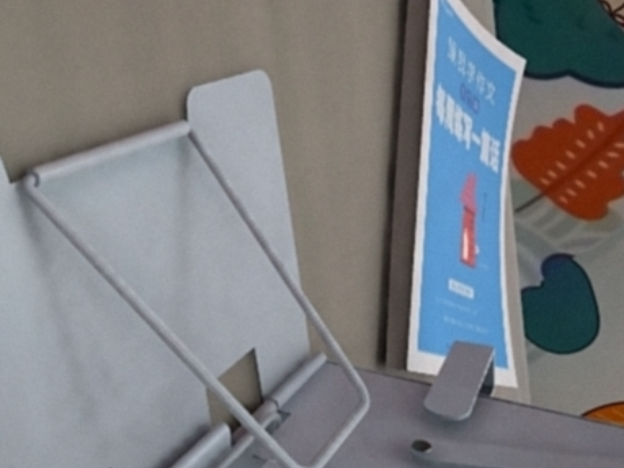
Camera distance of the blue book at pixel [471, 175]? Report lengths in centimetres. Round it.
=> approximately 50 centimetres
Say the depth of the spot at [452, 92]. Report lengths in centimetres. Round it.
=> approximately 47 centimetres
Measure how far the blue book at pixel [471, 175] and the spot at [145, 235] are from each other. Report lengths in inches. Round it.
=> approximately 12 inches
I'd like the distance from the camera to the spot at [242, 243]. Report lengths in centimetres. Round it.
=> approximately 28 centimetres
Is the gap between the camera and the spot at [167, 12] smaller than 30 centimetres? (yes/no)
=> yes
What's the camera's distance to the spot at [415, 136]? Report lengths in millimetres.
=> approximately 421 millimetres
